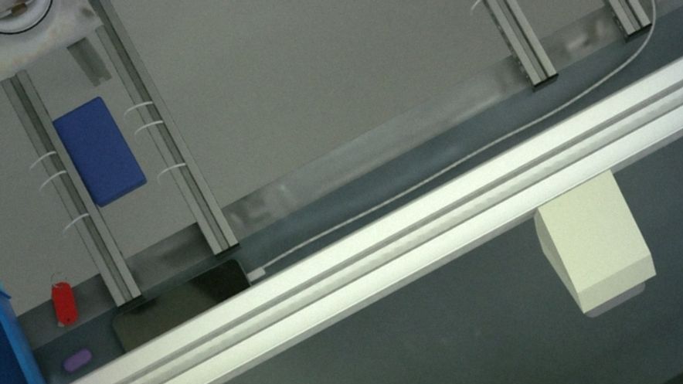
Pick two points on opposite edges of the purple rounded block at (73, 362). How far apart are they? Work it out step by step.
True size ≈ 3.4 cm
Edge pixels: (64, 369), (90, 352)
Size in the image = √((90 - 64)² + (369 - 352)²) = 31 px
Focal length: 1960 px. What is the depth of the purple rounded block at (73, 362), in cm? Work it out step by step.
Distance from the camera = focal length · true size / size in the image = 1960 · 3.4 / 31 = 215.0 cm
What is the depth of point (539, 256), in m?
2.180
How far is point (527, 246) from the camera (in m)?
2.182
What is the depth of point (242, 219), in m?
2.187
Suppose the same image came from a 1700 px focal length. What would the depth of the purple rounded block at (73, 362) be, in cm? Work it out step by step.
Distance from the camera = focal length · true size / size in the image = 1700 · 3.4 / 31 = 186.5 cm
